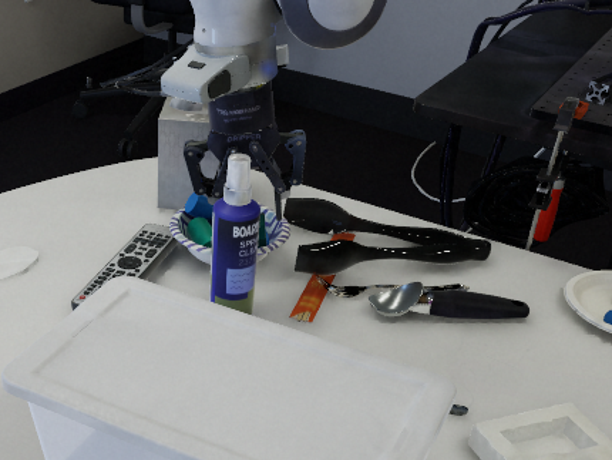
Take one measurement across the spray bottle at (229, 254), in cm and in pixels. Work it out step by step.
True size: about 5.1 cm
Edge pixels: (210, 253), (257, 256)
Apparent size = sqrt((257 - 210)^2 + (256 - 253)^2) = 47 px
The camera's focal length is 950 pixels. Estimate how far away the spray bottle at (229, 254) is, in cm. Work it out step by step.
Depth = focal length * true size / apparent size = 950 * 5.1 / 47 = 103.1 cm
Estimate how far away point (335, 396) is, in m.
0.774
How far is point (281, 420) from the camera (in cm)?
74.7
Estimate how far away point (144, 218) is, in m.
1.270
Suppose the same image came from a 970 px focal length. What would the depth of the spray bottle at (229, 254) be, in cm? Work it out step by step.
Depth = focal length * true size / apparent size = 970 * 5.1 / 47 = 105.3 cm
